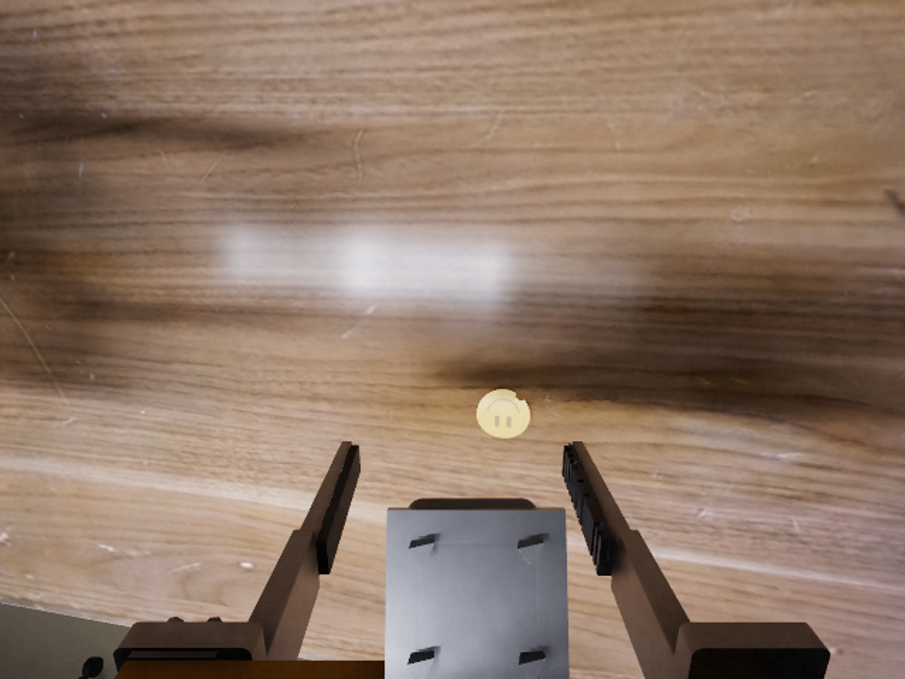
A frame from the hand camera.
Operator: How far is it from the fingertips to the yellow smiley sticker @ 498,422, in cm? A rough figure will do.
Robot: approximately 6 cm
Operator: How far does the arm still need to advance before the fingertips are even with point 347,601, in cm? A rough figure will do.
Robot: approximately 7 cm
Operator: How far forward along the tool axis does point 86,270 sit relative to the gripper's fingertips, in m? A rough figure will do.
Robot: approximately 0.10 m
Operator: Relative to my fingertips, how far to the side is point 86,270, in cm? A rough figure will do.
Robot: left: 19 cm
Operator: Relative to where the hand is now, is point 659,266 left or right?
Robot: right
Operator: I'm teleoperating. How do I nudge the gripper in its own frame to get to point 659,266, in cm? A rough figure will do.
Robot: right: 8 cm, then up: 6 cm, then forward: 5 cm
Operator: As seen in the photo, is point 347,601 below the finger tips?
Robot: yes
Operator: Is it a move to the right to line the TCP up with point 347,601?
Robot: no
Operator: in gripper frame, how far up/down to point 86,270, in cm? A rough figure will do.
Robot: up: 5 cm
